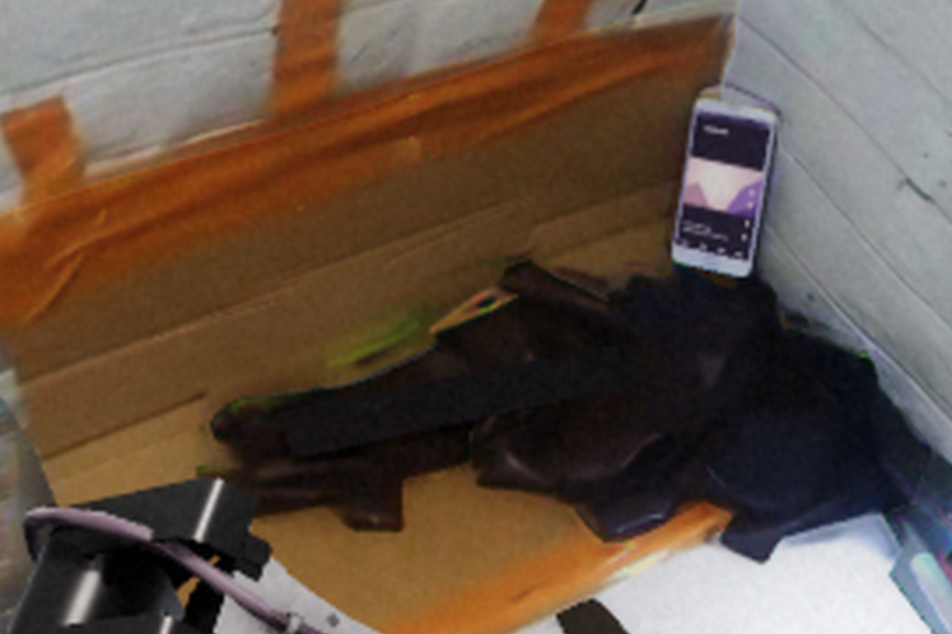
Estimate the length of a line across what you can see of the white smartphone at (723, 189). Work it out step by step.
Real span ~ 15.7 cm
Edges: (710, 272), (738, 105)
Span in the image = sqrt((738 - 710)**2 + (272 - 105)**2) = 169 px
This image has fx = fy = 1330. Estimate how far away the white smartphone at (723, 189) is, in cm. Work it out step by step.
Distance = focal length * real span / span in the image = 1330 * 15.7 / 169 = 123.6 cm
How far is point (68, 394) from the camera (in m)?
0.948
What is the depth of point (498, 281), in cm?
116.4
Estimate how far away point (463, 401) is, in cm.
107.3
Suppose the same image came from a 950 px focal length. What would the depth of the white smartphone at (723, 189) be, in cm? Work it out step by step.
Distance = focal length * real span / span in the image = 950 * 15.7 / 169 = 88.3 cm
